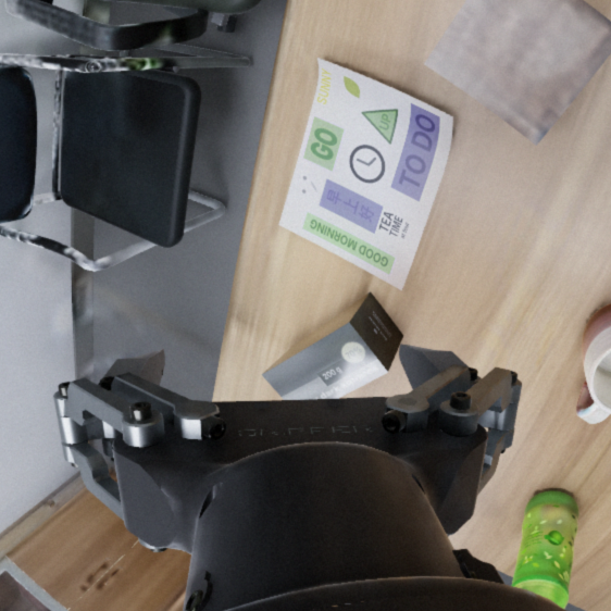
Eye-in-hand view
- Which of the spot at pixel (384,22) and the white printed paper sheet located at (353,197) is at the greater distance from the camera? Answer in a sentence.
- The more distant is the white printed paper sheet located at (353,197).
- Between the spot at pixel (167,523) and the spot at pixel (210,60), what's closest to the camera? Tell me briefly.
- the spot at pixel (167,523)
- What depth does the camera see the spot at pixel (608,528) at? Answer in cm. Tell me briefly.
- 51.6 centimeters or so.
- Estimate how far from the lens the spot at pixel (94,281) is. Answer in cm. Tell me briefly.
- Depth: 192.5 centimeters.
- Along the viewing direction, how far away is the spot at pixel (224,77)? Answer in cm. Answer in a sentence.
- I'd say 134.6 centimeters.
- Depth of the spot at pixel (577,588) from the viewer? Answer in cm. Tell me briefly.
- 56.5 centimeters.
